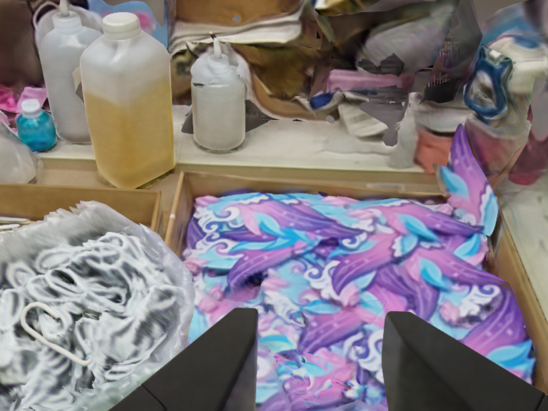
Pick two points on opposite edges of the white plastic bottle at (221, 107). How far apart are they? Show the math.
True span ≈ 7.2 cm
Endpoints: (192, 107), (245, 107)
Span in the image = 245 - 192 = 53 px
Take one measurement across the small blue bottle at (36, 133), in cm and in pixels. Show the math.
True span ≈ 5.2 cm
Endpoints: (34, 114), (39, 151)
Span in the image = √((39 - 34)² + (151 - 114)²) = 37 px
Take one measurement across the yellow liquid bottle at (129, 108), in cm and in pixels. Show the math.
True span ≈ 10.2 cm
Endpoints: (85, 112), (171, 106)
Span in the image = √((171 - 85)² + (112 - 106)²) = 86 px
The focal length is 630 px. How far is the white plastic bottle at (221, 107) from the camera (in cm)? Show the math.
Distance = focal length × true span / span in the image = 630 × 7.2 / 53 = 85.6 cm
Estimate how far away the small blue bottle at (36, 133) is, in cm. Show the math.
Distance = focal length × true span / span in the image = 630 × 5.2 / 37 = 88.5 cm
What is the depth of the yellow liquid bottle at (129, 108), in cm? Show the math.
Distance = focal length × true span / span in the image = 630 × 10.2 / 86 = 74.7 cm
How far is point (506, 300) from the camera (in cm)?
62.9
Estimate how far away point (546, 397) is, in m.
0.073
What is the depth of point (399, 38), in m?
0.809
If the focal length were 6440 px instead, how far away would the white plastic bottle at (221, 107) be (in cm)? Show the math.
Distance = focal length × true span / span in the image = 6440 × 7.2 / 53 = 874.9 cm
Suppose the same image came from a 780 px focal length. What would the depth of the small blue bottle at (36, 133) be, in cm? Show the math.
Distance = focal length × true span / span in the image = 780 × 5.2 / 37 = 109.6 cm
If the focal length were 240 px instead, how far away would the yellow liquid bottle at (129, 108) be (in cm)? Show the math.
Distance = focal length × true span / span in the image = 240 × 10.2 / 86 = 28.5 cm
